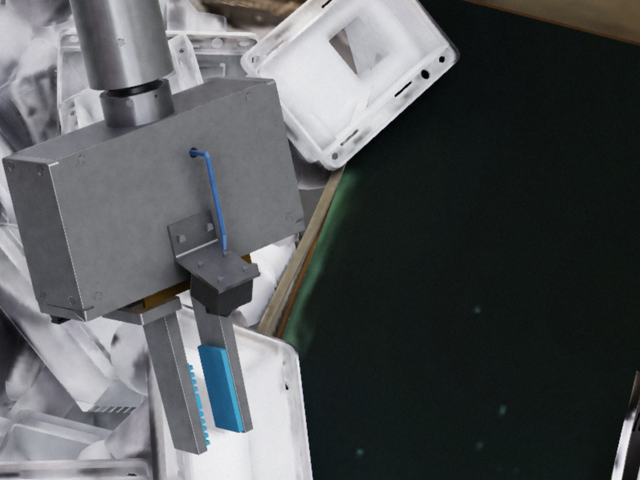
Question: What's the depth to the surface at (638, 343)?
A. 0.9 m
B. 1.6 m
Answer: B

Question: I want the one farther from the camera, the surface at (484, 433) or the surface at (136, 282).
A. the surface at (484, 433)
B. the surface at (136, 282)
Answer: A

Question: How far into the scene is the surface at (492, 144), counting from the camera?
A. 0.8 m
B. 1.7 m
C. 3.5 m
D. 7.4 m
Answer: B

